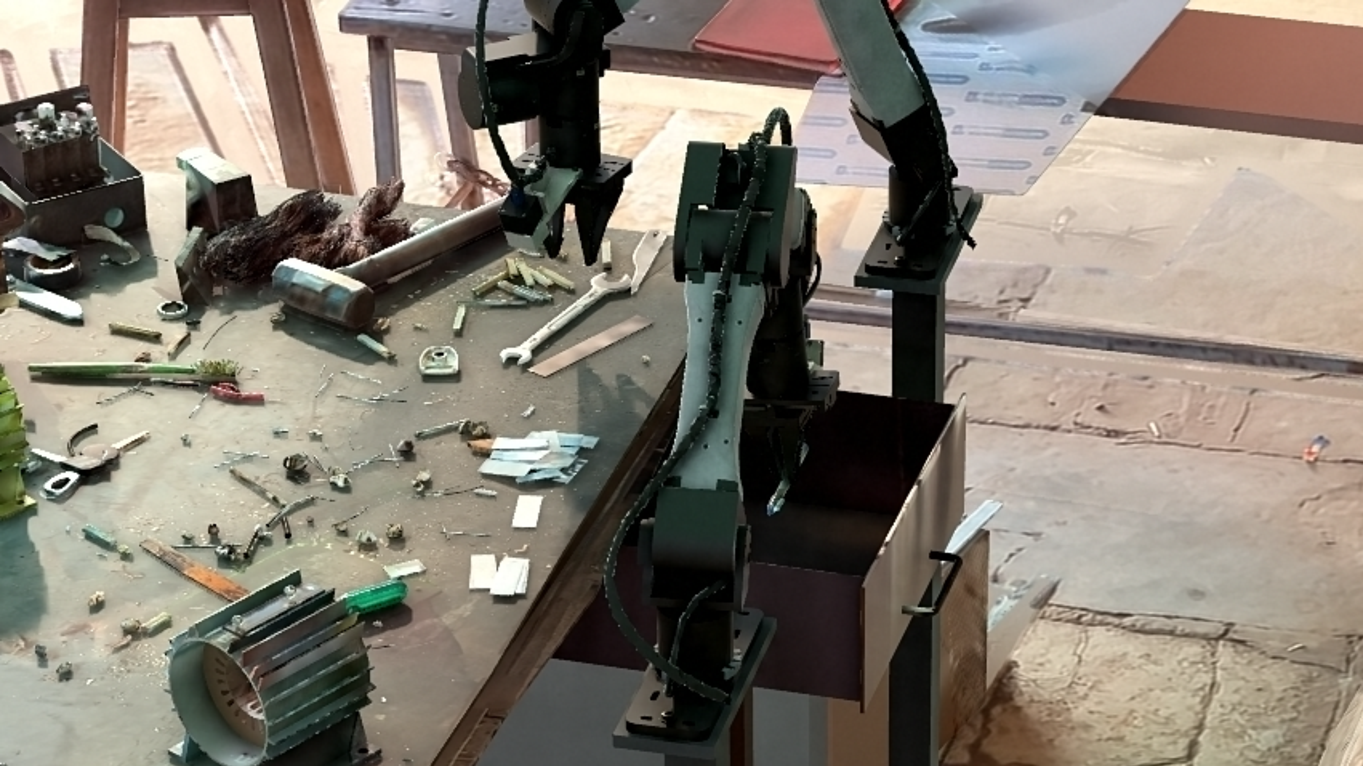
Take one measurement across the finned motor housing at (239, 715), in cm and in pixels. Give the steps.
True size ≈ 18.6 cm
Opposite edges: (170, 755), (365, 644)
Size in pixels = √((365 - 170)² + (755 - 644)²) = 224 px
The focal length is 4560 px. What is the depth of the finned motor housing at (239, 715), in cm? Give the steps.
Depth = focal length · true size / size in pixels = 4560 · 18.6 / 224 = 378.6 cm
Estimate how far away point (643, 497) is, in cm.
368.0
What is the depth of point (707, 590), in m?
3.686
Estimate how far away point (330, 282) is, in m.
4.290
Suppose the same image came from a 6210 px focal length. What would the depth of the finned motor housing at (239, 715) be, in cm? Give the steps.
Depth = focal length · true size / size in pixels = 6210 · 18.6 / 224 = 515.7 cm
